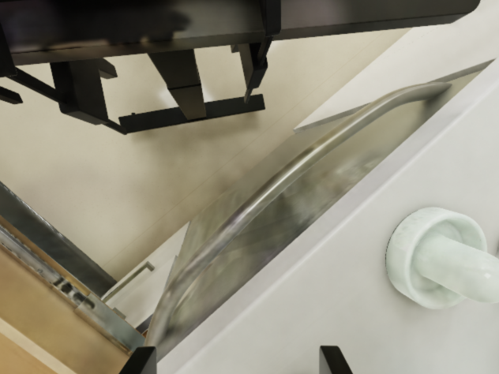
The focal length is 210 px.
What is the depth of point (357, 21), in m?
0.202
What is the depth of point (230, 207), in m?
0.618
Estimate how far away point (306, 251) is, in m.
0.209
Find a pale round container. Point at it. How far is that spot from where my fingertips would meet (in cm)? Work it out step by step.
Where the fingertips would meet: pixel (239, 356), depth: about 8.6 cm
Pale round container: pixel (428, 254), depth: about 20.4 cm
Forward = object depth - fingertip depth = 20.4 - 8.6 = 11.8 cm
Right of the fingertips: about 17.7 cm
Down from the fingertips: about 0.0 cm
Distance = sqrt(forward^2 + right^2 + down^2) = sqrt(11.8^2 + 17.7^2 + 0.0^2) = 21.3 cm
